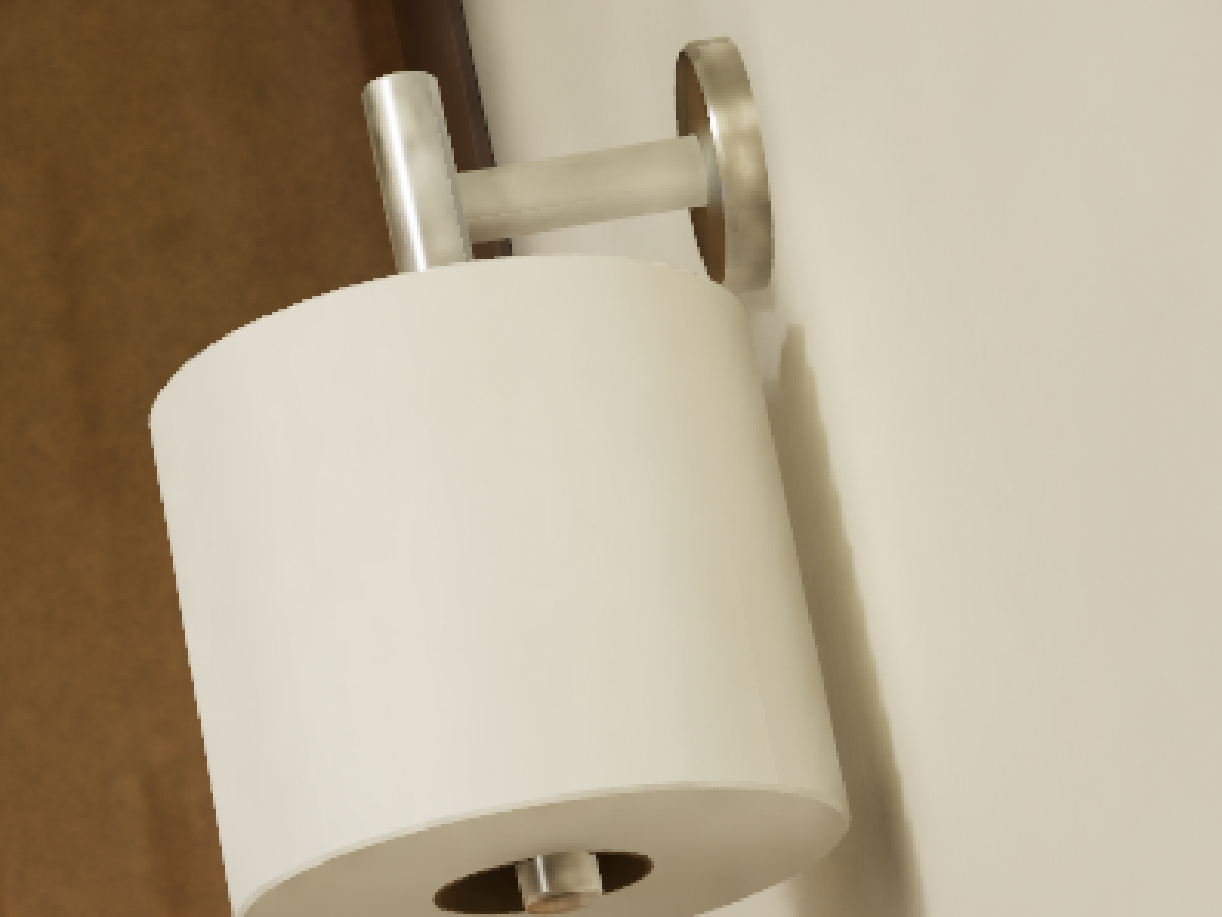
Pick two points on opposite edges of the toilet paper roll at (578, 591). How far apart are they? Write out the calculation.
Actual size ≈ 11.5 cm
Edge pixels: (192, 669), (795, 548)
Size in the image = √((795 - 192)² + (669 - 548)²) = 615 px
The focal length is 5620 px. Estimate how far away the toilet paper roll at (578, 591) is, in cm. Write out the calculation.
Depth = focal length · actual size / size in the image = 5620 · 11.5 / 615 = 105.1 cm
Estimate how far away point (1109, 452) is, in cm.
82.1
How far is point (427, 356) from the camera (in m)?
1.03
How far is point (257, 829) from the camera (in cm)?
103.6
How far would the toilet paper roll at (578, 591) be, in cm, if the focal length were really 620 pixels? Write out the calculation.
Depth = focal length · actual size / size in the image = 620 · 11.5 / 615 = 11.6 cm
